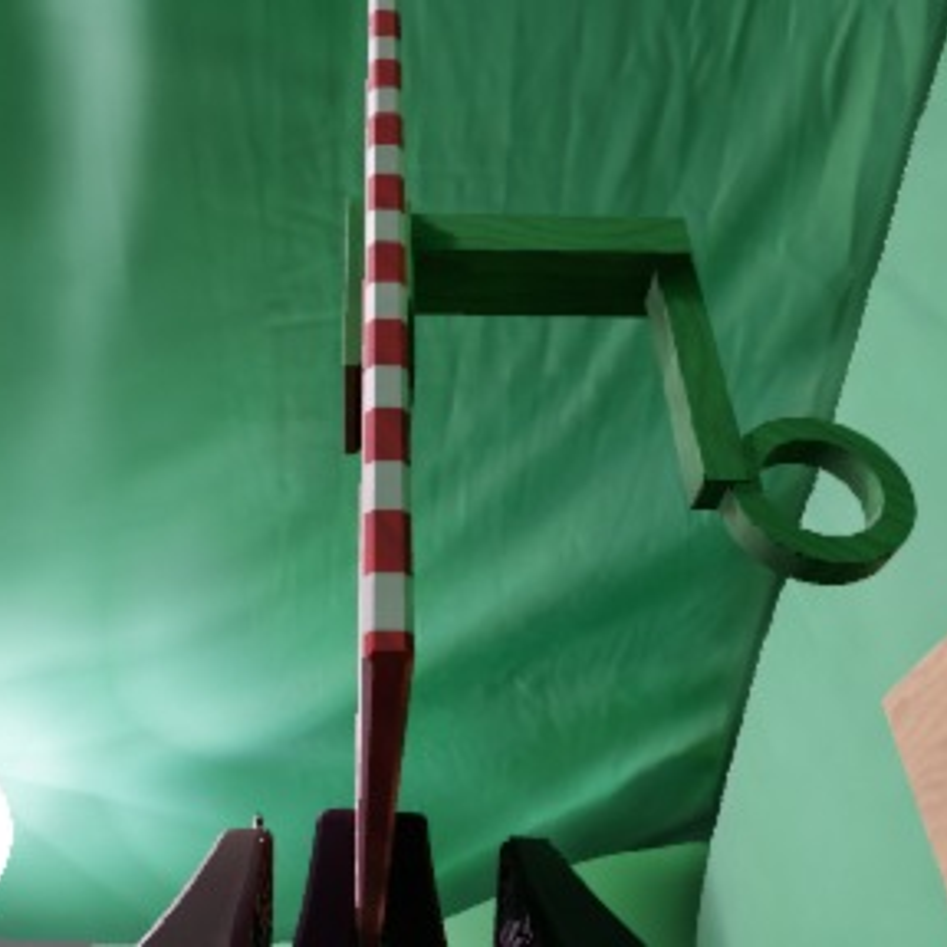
Prompt: How do I reposition the tool tip sideways and up or down so it's aimed at the hanger @ (596, 261) in cm?
Response: 4.9 cm right and 7.5 cm up, roughly.

Prompt: How far sideways, vertically and forward or back is point (514, 261) from the tool tip in cm?
Response: Shift 3.1 cm right, 7.5 cm up and 11.8 cm forward.

Prompt: Forward gap along the gripper's pointing direction between gripper tips and the hanger @ (596, 261) in cm?
Response: Still 11.8 cm.

